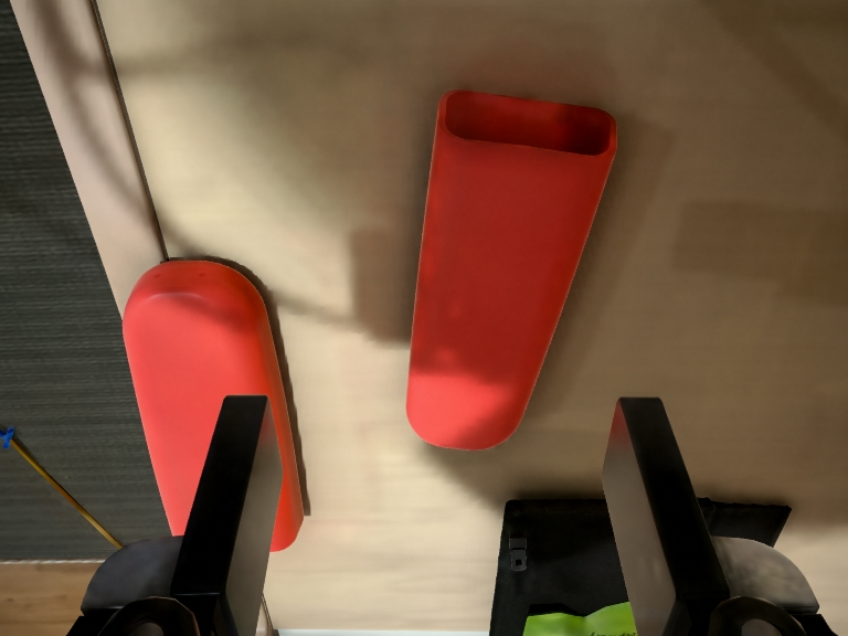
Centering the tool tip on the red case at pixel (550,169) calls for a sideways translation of 2.6 cm to the right.
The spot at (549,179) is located 6.9 cm from the end effector's fingertips.
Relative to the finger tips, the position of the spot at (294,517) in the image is lower.
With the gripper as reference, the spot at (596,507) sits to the right.
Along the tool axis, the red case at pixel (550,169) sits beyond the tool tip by 6.2 cm.
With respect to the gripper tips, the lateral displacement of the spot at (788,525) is 13.4 cm to the right.
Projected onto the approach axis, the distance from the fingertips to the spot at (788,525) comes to 7.8 cm.
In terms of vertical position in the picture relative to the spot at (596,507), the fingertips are further up.
